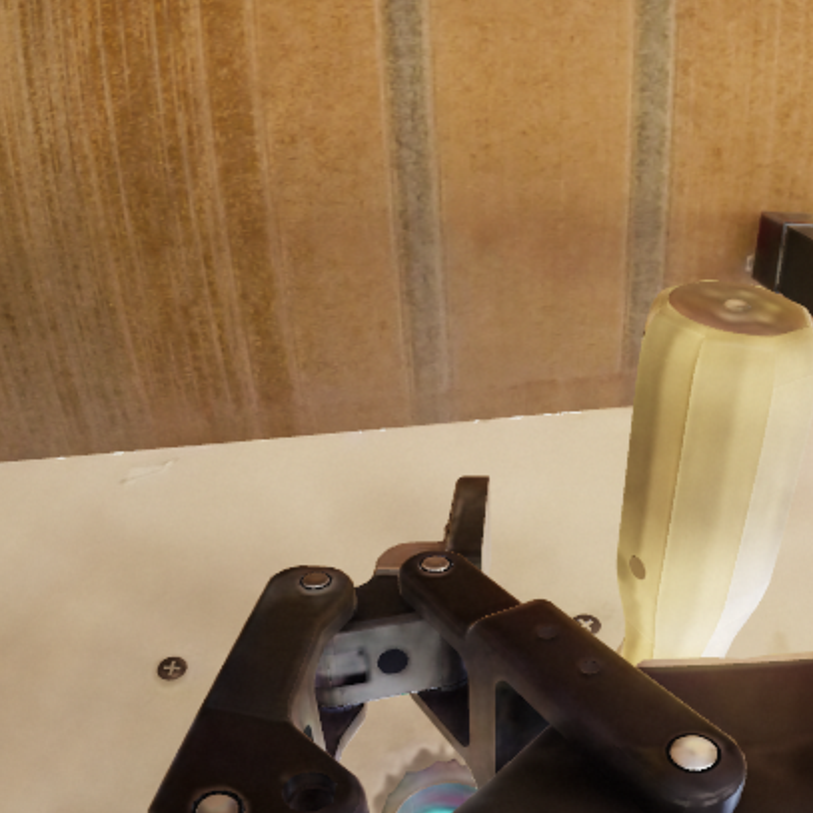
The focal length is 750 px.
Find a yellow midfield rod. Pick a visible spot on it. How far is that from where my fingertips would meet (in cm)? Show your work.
Where the fingertips would meet: at (655, 497), depth ≈ 17.2 cm
Yellow midfield rod: at (728, 478), depth ≈ 13.6 cm
Ahead = object depth - fingertip depth = 13.6 - 17.2 = -3.6 cm
Right of the fingertips ≈ 0.7 cm
Down from the fingertips ≈ -0.8 cm
Total distance = sqrt(ahead^2 + right^2 + down^2) = sqrt((-3.6)^2 + 0.7^2 + (-0.8)^2) = 3.8 cm
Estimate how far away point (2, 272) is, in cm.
83.2
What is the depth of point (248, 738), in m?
0.077
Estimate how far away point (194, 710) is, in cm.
24.9
